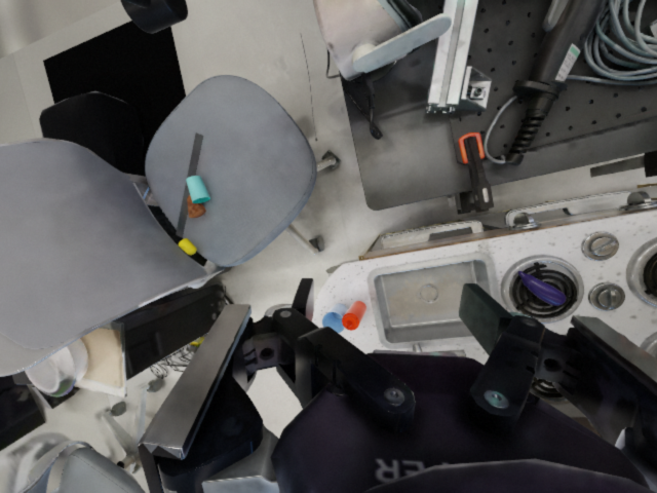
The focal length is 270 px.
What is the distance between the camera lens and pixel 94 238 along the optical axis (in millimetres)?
601

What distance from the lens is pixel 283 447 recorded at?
0.209 feet

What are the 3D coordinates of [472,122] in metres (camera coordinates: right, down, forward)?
(0.201, -0.172, 0.371)

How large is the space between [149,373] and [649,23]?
212.9 cm

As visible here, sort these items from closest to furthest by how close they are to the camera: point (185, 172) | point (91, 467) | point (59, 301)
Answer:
point (59, 301), point (185, 172), point (91, 467)

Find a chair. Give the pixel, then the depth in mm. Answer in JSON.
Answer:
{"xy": [67, 259], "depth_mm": 545}

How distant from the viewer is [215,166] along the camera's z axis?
0.77 meters

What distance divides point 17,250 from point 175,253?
287 millimetres

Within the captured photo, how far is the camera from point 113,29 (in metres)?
1.30

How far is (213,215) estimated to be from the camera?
797 millimetres

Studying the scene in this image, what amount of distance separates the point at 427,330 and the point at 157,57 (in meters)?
1.61

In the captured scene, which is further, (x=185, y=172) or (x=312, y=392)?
(x=185, y=172)

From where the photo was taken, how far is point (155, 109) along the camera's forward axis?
130.8cm

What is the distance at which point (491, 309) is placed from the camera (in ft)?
0.40

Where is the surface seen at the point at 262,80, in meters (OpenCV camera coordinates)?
(-0.279, -0.708, 1.159)

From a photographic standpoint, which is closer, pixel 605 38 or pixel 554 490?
pixel 554 490

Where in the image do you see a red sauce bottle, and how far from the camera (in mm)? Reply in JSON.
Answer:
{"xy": [352, 321], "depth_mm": 518}

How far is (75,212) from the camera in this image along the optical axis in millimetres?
605

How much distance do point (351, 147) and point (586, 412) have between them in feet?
3.65
